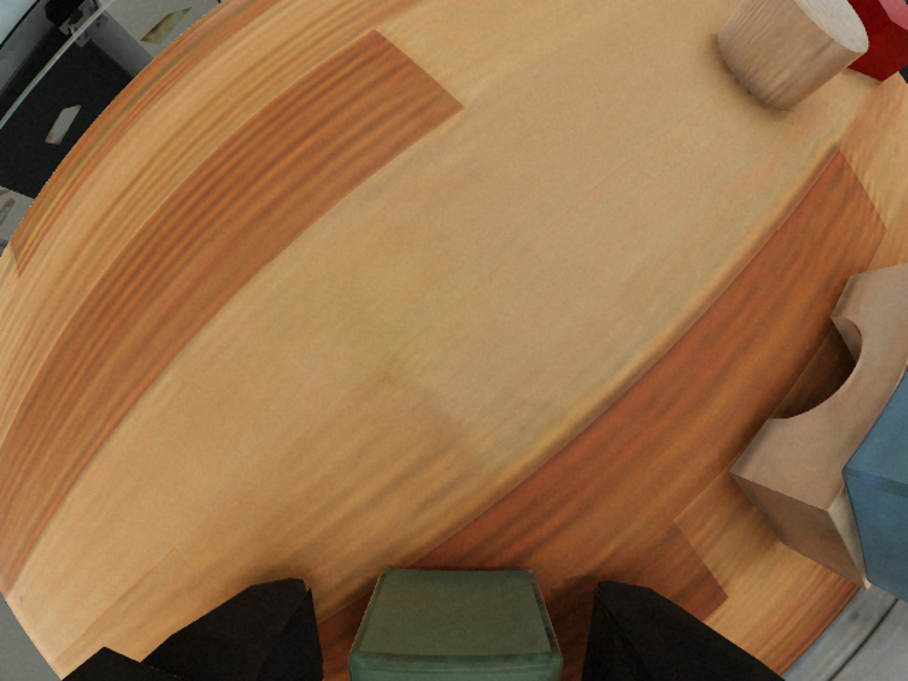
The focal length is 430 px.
right of the claw: the point at (6,456)? no
right of the claw: the point at (135,219)? no
right of the claw: the point at (773,639)? yes
Approach-axis distance from fingertips to the point at (135,219), please. Tell me briefly. About 0.010 m along the axis.
What forward distance along the gripper's pointing direction separates the fingertips from the point at (6,456)? Tell me briefly. 0.009 m along the approach axis.
